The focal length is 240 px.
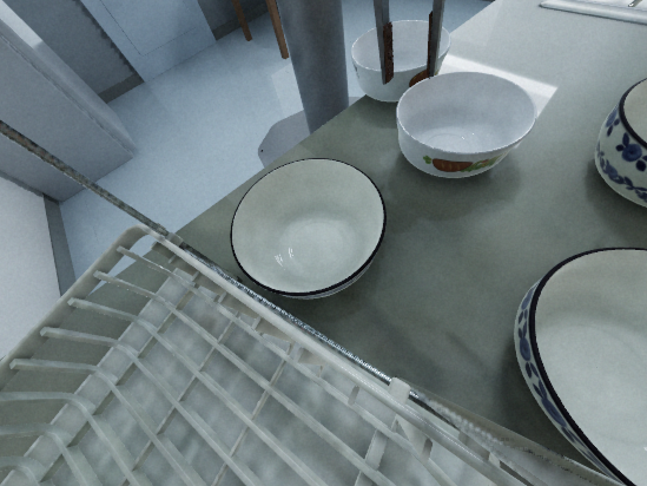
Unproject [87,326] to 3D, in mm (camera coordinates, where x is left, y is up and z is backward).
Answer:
(293, -101, -297)

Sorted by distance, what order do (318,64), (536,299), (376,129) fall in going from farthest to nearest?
1. (318,64)
2. (376,129)
3. (536,299)

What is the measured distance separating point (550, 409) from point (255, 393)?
213 millimetres

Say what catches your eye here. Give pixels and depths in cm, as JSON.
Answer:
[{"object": "white bowl", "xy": [481, 127], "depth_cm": 31.7}, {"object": "white dish rack", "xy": [559, 477], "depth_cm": 2.5}]

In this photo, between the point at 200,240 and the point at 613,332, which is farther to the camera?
the point at 200,240

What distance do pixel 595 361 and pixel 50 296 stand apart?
5.980ft

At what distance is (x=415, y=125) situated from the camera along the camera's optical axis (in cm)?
33.5

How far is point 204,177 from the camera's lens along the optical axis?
5.073ft

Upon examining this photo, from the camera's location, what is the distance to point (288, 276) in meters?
0.272

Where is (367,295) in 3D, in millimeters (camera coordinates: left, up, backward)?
(-45, -54, -260)

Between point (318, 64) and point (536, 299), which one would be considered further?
point (318, 64)

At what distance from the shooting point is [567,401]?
0.195 metres

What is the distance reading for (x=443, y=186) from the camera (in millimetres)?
302

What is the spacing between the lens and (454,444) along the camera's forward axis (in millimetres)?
85

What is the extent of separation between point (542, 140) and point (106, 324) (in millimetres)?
592

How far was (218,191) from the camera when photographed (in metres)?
1.469

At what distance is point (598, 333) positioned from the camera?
21.1 centimetres

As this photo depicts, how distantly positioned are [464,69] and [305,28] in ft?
1.276
